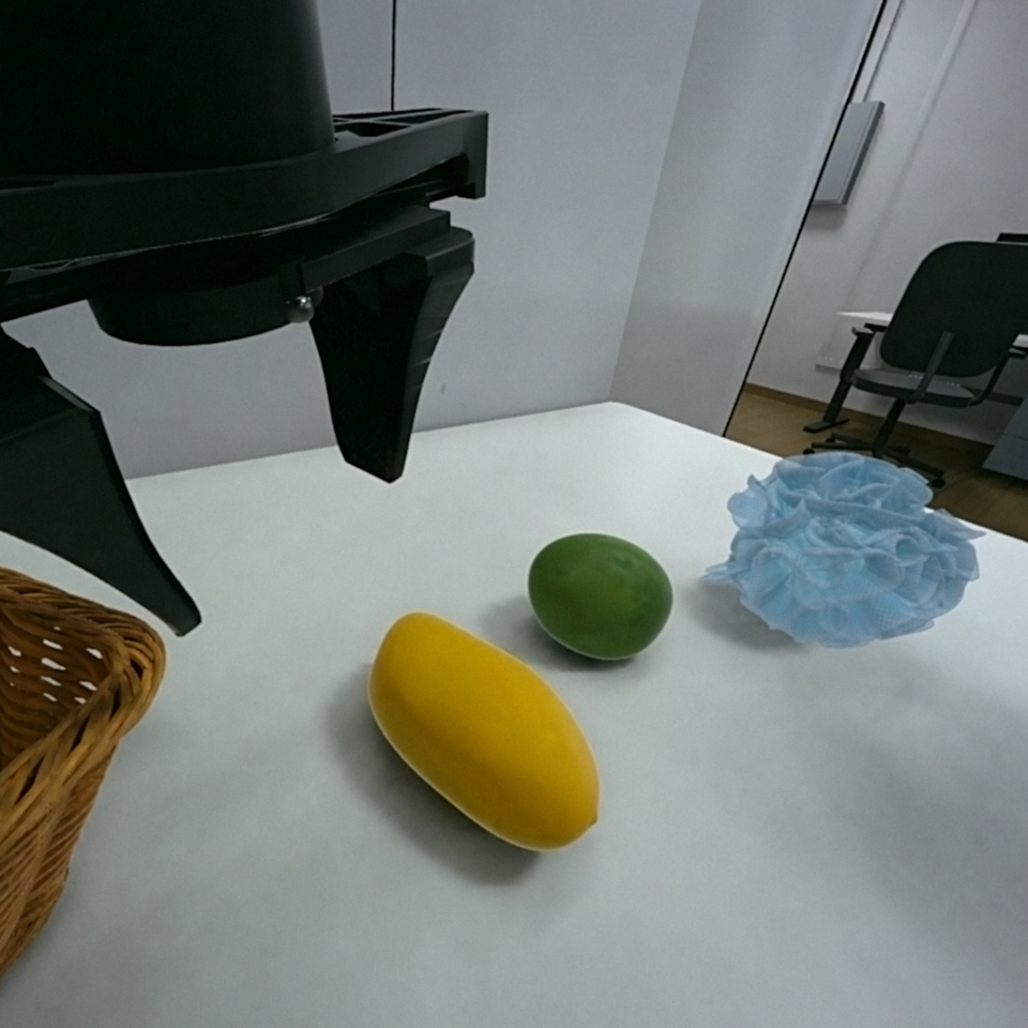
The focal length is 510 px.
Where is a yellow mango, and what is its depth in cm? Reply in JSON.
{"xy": [547, 802], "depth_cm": 17.3}
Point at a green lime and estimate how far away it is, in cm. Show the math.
Location: (630, 610)
Endpoints: (532, 561), (664, 627)
Size in pixels = sqrt((664 - 532)**2 + (627 - 561)**2) = 148 px
Physical size ~ 8.0 cm
Distance from the camera = focal length * physical size / size in pixels = 510 * 8.0 / 148 = 27.6 cm
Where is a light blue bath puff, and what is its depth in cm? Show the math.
Location: (807, 562)
Endpoints: (815, 641), (883, 460)
Size in pixels = sqrt((883 - 815)**2 + (641 - 460)**2) = 193 px
Physical size ~ 11.1 cm
Distance from the camera = focal length * physical size / size in pixels = 510 * 11.1 / 193 = 29.3 cm
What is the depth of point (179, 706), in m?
0.245
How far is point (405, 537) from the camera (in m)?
0.397
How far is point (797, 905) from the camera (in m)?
0.191
